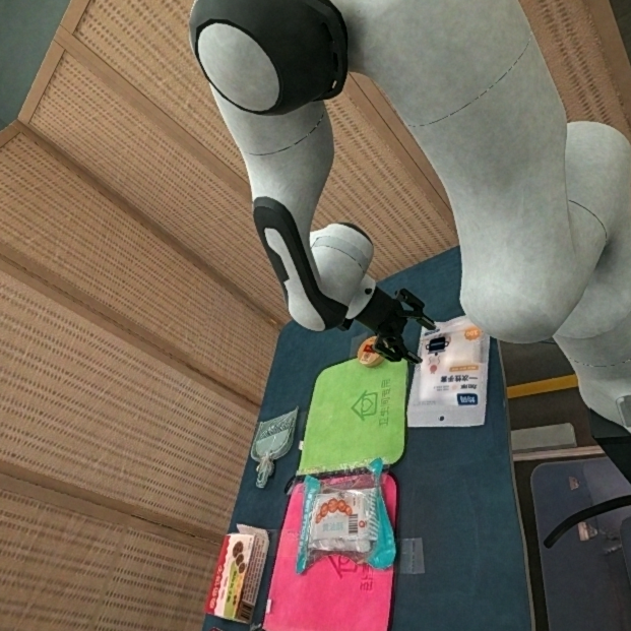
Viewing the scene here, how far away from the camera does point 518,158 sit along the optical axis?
337mm

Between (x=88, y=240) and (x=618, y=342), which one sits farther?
(x=88, y=240)

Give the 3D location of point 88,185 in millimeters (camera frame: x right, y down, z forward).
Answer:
(-826, -474, 1557)

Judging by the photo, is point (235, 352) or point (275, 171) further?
point (235, 352)

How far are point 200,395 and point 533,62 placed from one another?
1.46 m

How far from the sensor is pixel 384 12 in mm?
285

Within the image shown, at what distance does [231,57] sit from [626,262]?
1.428 feet

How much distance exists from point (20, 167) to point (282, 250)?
4.253 ft

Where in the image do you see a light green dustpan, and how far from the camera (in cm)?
(276, 443), 109.1 cm

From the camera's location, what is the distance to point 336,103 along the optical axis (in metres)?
1.11

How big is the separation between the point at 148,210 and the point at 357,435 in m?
1.23

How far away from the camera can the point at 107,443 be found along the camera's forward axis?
1308mm

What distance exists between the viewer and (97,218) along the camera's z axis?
4.992 ft

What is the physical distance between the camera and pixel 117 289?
4.793 ft

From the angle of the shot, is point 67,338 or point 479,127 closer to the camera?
point 479,127

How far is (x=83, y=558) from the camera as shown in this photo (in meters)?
1.22

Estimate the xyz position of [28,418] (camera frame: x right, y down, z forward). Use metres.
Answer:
(-0.790, 0.283, 1.181)

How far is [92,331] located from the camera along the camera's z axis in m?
1.34

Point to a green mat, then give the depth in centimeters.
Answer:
[340, 425], 99.3 centimeters
